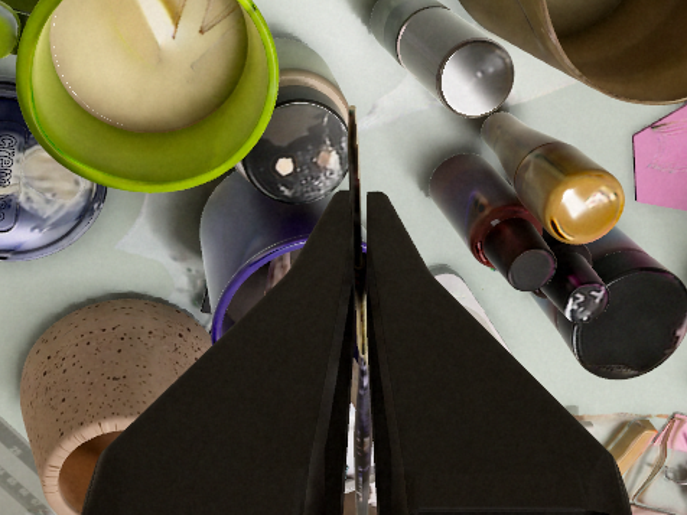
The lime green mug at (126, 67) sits 8in from the gripper's fingertips.
